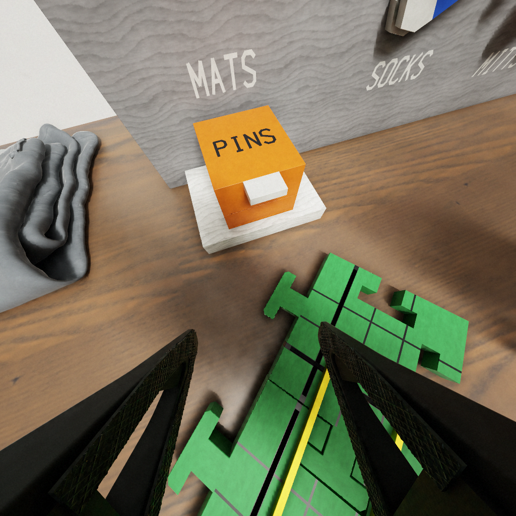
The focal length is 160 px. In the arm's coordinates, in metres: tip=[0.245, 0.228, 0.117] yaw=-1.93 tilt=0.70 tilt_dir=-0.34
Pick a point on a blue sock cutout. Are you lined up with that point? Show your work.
Blue sock cutout: pixel (390, 25)
Where the gripper would land, going straight down: (260, 326)
Offset right in the picture ≈ 0.134 m
Offset up in the picture ≈ 0.249 m
Picture right, in the arm's axes = (cos(yaw), sin(yaw)) = (cos(-1.93), sin(-1.93)) = (-0.352, -0.936)
Picture up, in the arm's axes = (-sin(yaw), cos(yaw)) = (0.936, -0.352)
Move = offset right * picture right + offset up * picture up = 0.134 * (-0.352, -0.936) + 0.249 * (0.936, -0.352) = (0.186, -0.213) m
New position = tip + move = (0.245, 0.228) + (0.186, -0.213) = (0.431, 0.015) m
Length of the move = sqrt(0.186^2 + (-0.213)^2) = 0.283 m
Lined up (within 0.02 m)? 0.283 >= 0.02, so no
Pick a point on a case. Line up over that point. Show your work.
Case: pixel (267, 185)
Where the gripper would land, going straight down: (260, 326)
Offset right in the picture ≈ 0.013 m
Offset up in the picture ≈ 0.102 m
Picture right, in the arm's axes = (cos(yaw), sin(yaw)) = (cos(-1.93), sin(-1.93)) = (-0.352, -0.936)
Picture up, in the arm's axes = (-sin(yaw), cos(yaw)) = (0.936, -0.352)
Move = offset right * picture right + offset up * picture up = 0.013 * (-0.352, -0.936) + 0.102 * (0.936, -0.352) = (0.091, -0.048) m
New position = tip + move = (0.245, 0.228) + (0.091, -0.048) = (0.336, 0.180) m
Length of the move = sqrt(0.091^2 + (-0.048)^2) = 0.103 m
Lined up before the move (within 0.02 m)? 0.103 >= 0.02, so no
